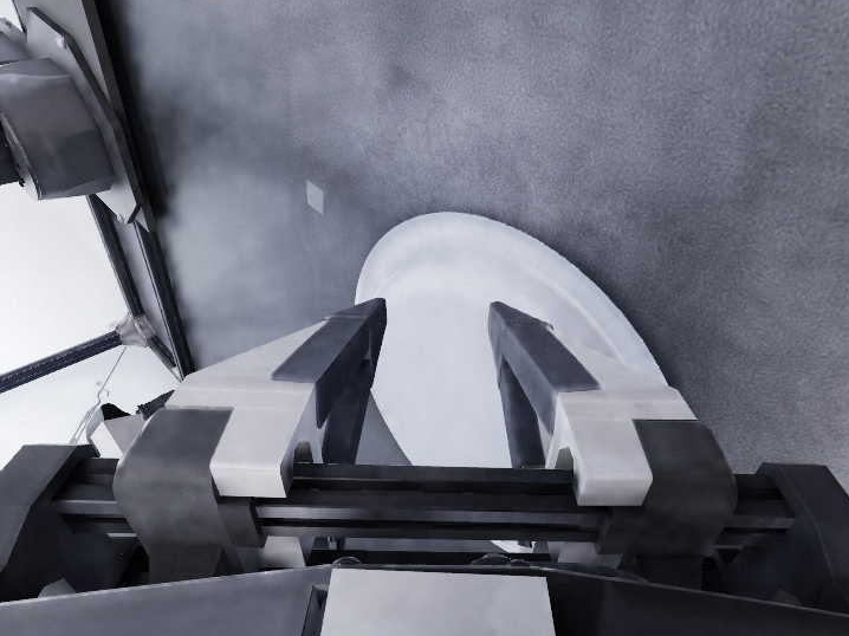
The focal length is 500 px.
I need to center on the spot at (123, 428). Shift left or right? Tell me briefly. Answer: Easy: left.
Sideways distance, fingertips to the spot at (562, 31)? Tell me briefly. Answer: 48 mm to the right or so.
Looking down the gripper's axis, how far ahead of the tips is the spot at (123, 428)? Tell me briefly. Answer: 117 mm forward.
